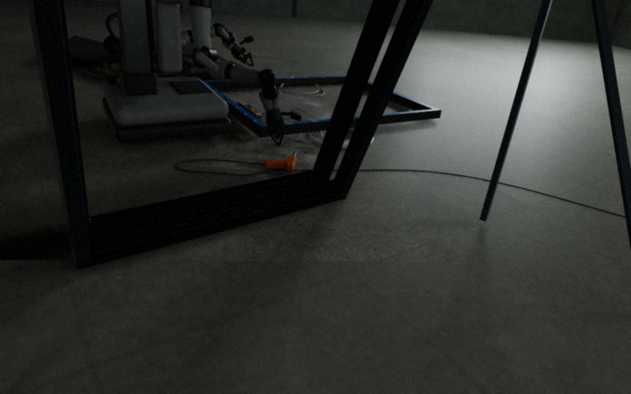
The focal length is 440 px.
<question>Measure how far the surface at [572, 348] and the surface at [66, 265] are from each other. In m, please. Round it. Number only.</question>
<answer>1.3</answer>
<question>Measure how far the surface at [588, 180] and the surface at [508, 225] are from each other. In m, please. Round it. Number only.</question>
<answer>0.7</answer>
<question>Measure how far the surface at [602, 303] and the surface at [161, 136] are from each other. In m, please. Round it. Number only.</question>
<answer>1.7</answer>
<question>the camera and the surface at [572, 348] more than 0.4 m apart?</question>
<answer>yep</answer>
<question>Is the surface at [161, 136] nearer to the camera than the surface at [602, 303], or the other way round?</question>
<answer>surface at [602, 303]</answer>
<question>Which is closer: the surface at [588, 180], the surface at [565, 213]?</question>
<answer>surface at [565, 213]</answer>
